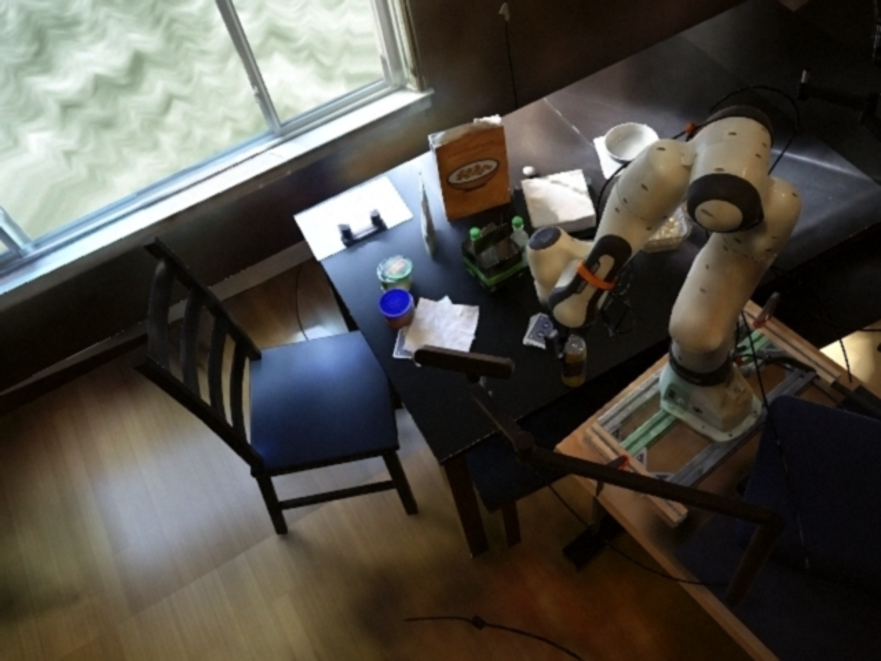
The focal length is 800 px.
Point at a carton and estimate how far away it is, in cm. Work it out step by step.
Location: (467, 176)
Opposite edges: (436, 175), (507, 160)
Size in the image = √((507 - 436)² + (175 - 160)²) = 73 px
True size ≈ 20.2 cm
Depth = focal length · true size / size in the image = 800 · 20.2 / 73 = 221.4 cm
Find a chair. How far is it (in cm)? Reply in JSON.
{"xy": [321, 384], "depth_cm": 235.0}
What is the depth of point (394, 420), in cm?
225.4
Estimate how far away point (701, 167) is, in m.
1.206
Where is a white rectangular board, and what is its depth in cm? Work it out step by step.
Location: (355, 212)
Opposite edges: (306, 239), (399, 196)
Size in the image = √((399 - 306)² + (239 - 196)²) = 102 px
True size ≈ 29.9 cm
Depth = focal length · true size / size in the image = 800 · 29.9 / 102 = 234.5 cm
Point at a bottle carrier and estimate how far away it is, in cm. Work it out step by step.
Location: (507, 262)
Opposite edges: (468, 272), (516, 243)
Size in the image = √((516 - 468)² + (272 - 243)²) = 56 px
True size ≈ 15.5 cm
Depth = focal length · true size / size in the image = 800 · 15.5 / 56 = 221.4 cm
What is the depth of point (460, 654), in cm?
231.2
